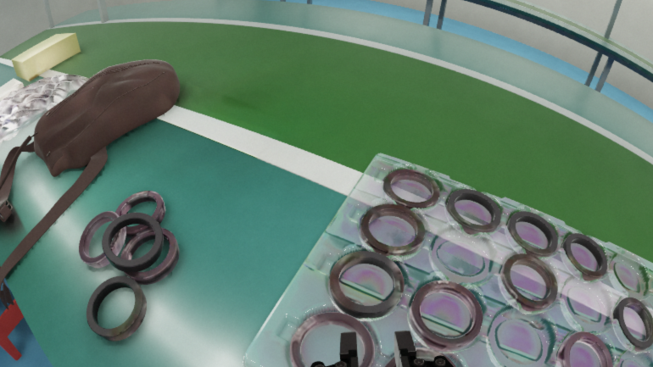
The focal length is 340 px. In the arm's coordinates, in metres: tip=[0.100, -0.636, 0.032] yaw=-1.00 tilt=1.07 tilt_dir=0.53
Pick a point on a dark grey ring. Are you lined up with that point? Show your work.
Dark grey ring: pixel (142, 264)
Going straight down, the gripper lands at: (367, 363)
Gap right in the image ≈ -0.179 m
Gap up in the image ≈ 0.067 m
Image right, in the arm's axes = (cos(yaw), sin(yaw)) = (cos(-1.00), sin(-1.00)) = (0.540, -0.841)
Image up, in the arm's axes = (-sin(yaw), cos(yaw)) = (0.841, 0.540)
Move = gap right × image right + gap up × image up = -0.179 × (0.540, -0.841) + 0.067 × (0.841, 0.540) = (-0.040, 0.187) m
Target = tip + move = (0.100, -0.636) + (-0.040, 0.187) = (0.060, -0.449) m
Distance to move = √((-0.040)² + 0.187²) = 0.191 m
Lined up (within 0.02 m)? 0.191 ≥ 0.02, so no
